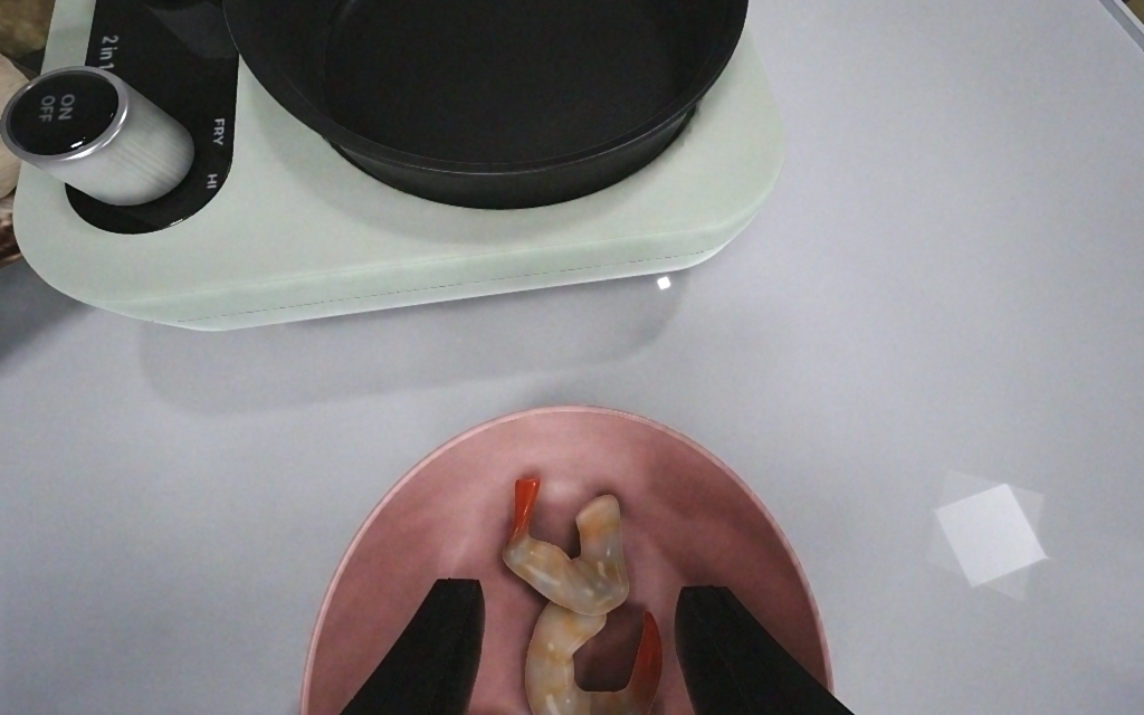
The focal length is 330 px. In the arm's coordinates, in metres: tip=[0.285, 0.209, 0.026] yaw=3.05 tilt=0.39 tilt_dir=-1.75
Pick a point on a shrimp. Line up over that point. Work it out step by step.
Shrimp: pixel (568, 582)
Going straight down, the gripper lands at: (574, 587)
Offset right in the picture ≈ -0.002 m
Offset up in the picture ≈ 0.001 m
Picture right, in the arm's axes = (cos(yaw), sin(yaw)) = (cos(3.05), sin(3.05)) = (-0.996, 0.091)
Picture up, in the arm's axes = (-sin(yaw), cos(yaw)) = (-0.091, -0.996)
Move = offset right × picture right + offset up × picture up = -0.002 × (-0.996, 0.091) + 0.001 × (-0.091, -0.996) = (0.002, -0.001) m
New position = tip + move = (0.285, 0.209) + (0.002, -0.001) = (0.287, 0.208) m
Length of the move = √(0.002² + (-0.001)²) = 0.002 m
Lined up already (within 0.02 m)? 0.002 < 0.02, so yes
